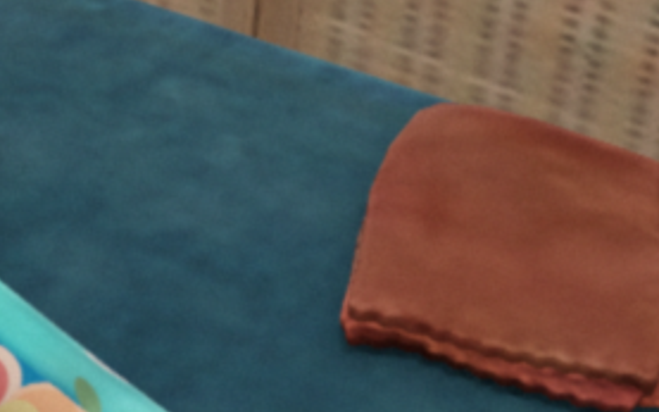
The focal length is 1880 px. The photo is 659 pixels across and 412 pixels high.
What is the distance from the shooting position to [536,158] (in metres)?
0.797

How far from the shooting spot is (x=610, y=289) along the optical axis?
0.725 m

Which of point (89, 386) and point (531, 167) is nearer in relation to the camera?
point (89, 386)

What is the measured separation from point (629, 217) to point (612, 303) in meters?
0.060

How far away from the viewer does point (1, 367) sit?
1.997ft

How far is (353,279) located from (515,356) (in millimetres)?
69

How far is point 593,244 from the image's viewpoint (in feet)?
2.457

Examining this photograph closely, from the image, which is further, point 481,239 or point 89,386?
point 481,239

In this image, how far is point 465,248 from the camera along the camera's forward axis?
0.738m

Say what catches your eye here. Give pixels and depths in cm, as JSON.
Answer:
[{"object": "plastic wrap roll", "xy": [34, 410], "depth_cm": 59.7}, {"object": "reddish-brown cloth", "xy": [574, 298], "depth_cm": 71.8}]

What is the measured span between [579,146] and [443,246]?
0.103 m

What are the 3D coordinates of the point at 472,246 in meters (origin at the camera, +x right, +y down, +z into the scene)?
(0.056, 0.016, 0.739)

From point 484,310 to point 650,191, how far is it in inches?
4.62

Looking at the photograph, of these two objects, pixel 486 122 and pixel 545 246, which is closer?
pixel 545 246

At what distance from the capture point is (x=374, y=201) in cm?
76.2

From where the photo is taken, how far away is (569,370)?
69.4 cm

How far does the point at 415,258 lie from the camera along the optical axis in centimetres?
73.0

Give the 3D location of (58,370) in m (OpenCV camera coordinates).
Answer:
(-0.088, 0.053, 0.605)
